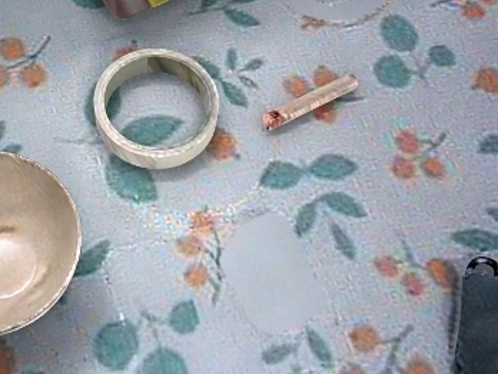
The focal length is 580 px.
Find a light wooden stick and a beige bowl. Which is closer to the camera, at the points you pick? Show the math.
Light wooden stick: at (294, 108), depth ≈ 44.3 cm
Beige bowl: at (10, 231), depth ≈ 40.2 cm
Depths: 40.2 < 44.3
Closer: beige bowl
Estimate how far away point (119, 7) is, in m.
0.45
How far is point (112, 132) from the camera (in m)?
0.42
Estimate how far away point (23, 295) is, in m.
0.39
